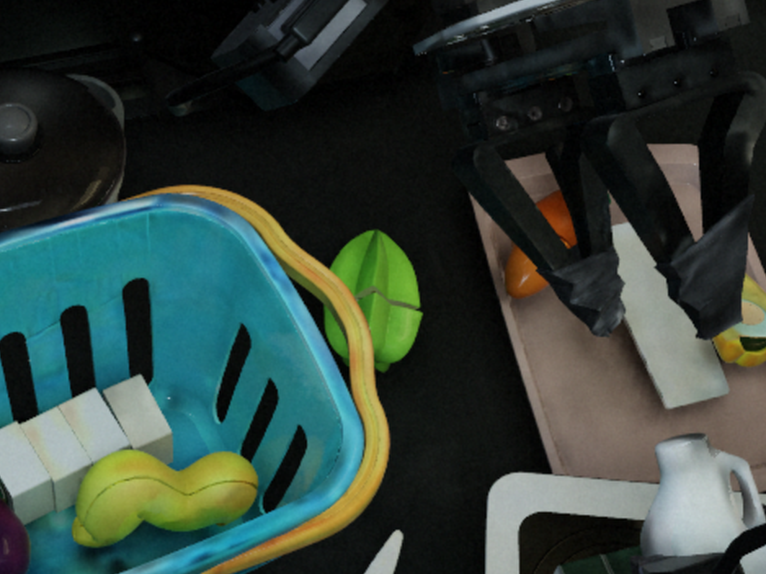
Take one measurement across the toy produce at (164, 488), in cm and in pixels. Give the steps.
Real size ≈ 8.9 cm
Edge pixels: (75, 504), (256, 473)
Apparent size = √((256 - 75)² + (504 - 473)²) = 184 px
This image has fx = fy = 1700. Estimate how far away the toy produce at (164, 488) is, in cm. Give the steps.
Distance = focal length × real size / apparent size = 1700 × 8.9 / 184 = 82.2 cm
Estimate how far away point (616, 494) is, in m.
0.837
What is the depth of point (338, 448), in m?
0.738
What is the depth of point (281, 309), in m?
0.777
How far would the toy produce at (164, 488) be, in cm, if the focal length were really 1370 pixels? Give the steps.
Distance = focal length × real size / apparent size = 1370 × 8.9 / 184 = 66.3 cm
